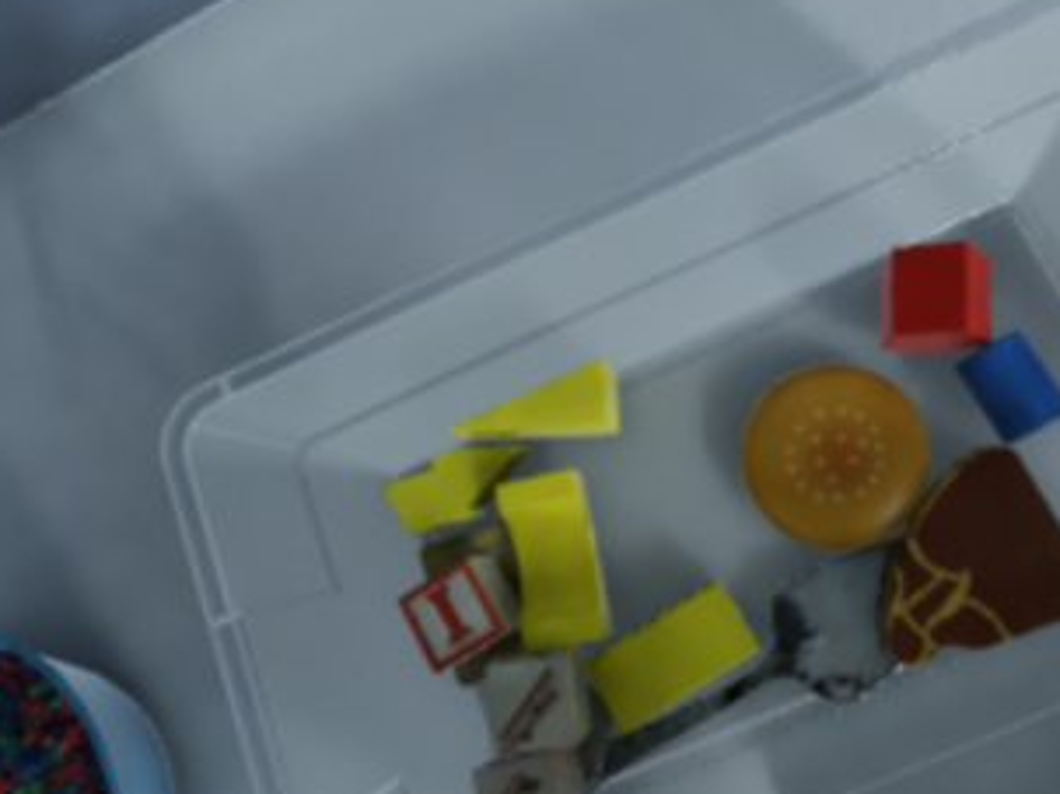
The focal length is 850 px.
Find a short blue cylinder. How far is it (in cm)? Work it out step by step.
Location: (1016, 376)
Opposite edges: (986, 346), (1041, 429)
Apparent size = √((1041 − 986)² + (429 − 346)²) = 100 px
Physical size ≈ 3.4 cm
Distance from the camera = focal length × physical size / apparent size = 850 × 3.4 / 100 = 28.9 cm
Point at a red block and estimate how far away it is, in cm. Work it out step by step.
Location: (956, 309)
Opposite edges: (881, 297), (990, 297)
Apparent size = 990 − 881 = 109 px
Physical size ≈ 3.8 cm
Distance from the camera = focal length × physical size / apparent size = 850 × 3.8 / 109 = 29.6 cm
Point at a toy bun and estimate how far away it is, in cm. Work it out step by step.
Location: (834, 473)
Opposite edges: (741, 456), (929, 456)
Apparent size = 929 − 741 = 188 px
Physical size ≈ 6.9 cm
Distance from the camera = focal length × physical size / apparent size = 850 × 6.9 / 188 = 31.2 cm
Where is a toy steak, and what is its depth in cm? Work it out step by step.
Location: (970, 522)
Opposite edges: (884, 626), (1056, 514)
Apparent size = √((1056 − 884)² + (626 − 514)²) = 205 px
Physical size ≈ 7.4 cm
Distance from the camera = focal length × physical size / apparent size = 850 × 7.4 / 205 = 30.7 cm
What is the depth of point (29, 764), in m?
0.313
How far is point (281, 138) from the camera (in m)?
0.403
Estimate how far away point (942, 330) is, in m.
0.298
